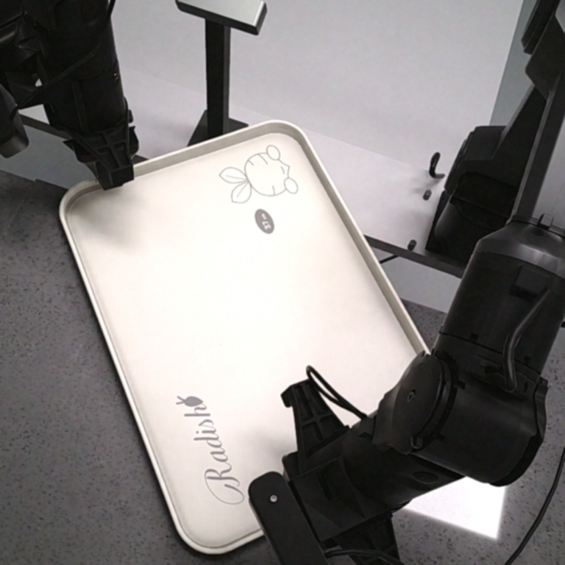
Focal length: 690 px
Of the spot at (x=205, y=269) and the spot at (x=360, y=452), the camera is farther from the spot at (x=205, y=269).
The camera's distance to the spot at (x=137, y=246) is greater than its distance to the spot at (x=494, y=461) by 31.3 cm.
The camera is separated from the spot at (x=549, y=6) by 39.1 cm.
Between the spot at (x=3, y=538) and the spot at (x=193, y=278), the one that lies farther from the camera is the spot at (x=193, y=278).
